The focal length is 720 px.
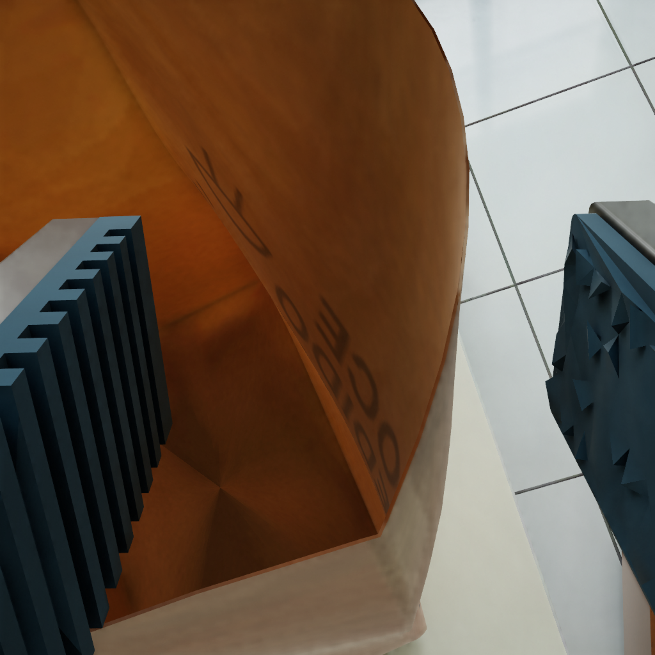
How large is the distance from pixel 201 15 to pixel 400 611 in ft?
0.314

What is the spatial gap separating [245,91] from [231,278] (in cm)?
23.0

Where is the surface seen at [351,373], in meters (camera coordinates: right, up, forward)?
(0.006, -0.011, 0.172)

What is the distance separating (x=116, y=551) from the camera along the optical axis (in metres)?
0.059

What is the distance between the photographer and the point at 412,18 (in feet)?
0.253

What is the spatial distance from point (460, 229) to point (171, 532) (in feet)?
0.965

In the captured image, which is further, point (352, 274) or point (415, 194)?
point (352, 274)

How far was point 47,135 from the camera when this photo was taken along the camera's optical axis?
8.51 inches

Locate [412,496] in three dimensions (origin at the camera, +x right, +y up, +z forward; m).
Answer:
(0.008, -0.015, 0.066)

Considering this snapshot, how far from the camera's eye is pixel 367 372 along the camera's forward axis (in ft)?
0.522

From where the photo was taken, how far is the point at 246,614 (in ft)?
0.229

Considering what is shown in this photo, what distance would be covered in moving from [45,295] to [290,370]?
294mm

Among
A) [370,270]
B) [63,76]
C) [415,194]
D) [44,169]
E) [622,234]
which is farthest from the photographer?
[44,169]

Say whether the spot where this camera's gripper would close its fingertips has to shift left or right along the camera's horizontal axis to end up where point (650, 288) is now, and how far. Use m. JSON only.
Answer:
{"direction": "right", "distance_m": 0.021}

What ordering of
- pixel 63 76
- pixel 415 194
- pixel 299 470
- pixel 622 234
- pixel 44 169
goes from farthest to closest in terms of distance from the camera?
1. pixel 299 470
2. pixel 44 169
3. pixel 63 76
4. pixel 415 194
5. pixel 622 234

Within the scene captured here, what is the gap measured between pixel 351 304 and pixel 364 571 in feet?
0.288

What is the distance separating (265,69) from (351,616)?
3.20 inches

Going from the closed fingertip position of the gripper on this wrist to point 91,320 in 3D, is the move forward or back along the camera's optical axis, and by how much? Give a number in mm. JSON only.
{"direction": "back", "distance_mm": 18}

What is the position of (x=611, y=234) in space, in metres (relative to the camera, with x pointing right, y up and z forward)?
(0.025, 0.008, 0.063)

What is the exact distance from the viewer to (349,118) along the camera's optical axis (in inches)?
4.03

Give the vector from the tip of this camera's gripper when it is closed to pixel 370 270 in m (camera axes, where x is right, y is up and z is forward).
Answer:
(0.005, 0.010, 0.054)

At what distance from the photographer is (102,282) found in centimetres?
5.8

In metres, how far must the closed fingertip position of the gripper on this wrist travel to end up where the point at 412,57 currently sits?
0.031

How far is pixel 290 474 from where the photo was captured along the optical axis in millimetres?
330

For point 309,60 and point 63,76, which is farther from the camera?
point 63,76

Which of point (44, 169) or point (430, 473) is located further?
point (44, 169)

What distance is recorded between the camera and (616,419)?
59mm
